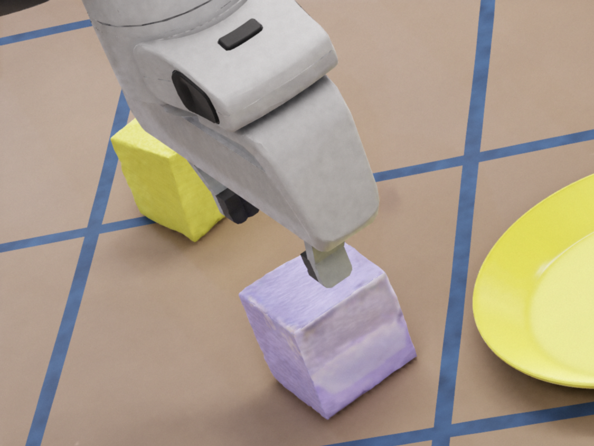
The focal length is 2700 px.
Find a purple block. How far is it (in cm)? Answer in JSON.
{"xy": [341, 323], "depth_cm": 138.0}
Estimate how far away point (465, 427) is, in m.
1.362
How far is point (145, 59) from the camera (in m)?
1.264
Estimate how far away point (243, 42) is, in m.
1.248
